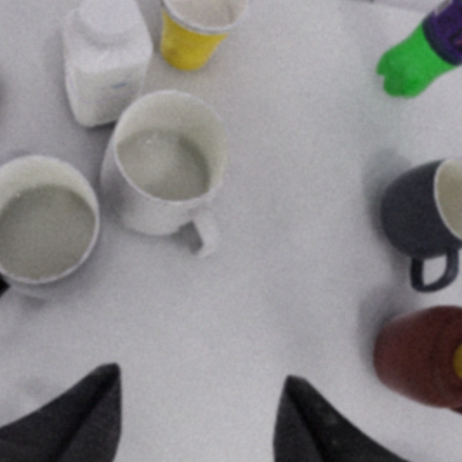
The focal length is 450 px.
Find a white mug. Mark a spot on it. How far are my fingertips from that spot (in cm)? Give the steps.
Where the fingertips would meet: pixel (200, 399), depth: about 11.8 cm
White mug: pixel (146, 155), depth: about 37.4 cm
Forward = object depth - fingertip depth = 37.4 - 11.8 = 25.6 cm
Right of the fingertips: about -5.0 cm
Down from the fingertips: about -11.2 cm
Distance = sqrt(forward^2 + right^2 + down^2) = sqrt(25.6^2 + (-5.0)^2 + (-11.2)^2) = 28.4 cm
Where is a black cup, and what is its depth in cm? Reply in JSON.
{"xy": [33, 200], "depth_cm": 33.8}
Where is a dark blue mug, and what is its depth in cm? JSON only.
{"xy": [438, 190], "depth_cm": 43.5}
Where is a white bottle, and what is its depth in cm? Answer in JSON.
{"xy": [99, 75], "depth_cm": 29.1}
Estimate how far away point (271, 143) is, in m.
0.417
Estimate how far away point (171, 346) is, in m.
0.361
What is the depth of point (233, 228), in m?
0.392
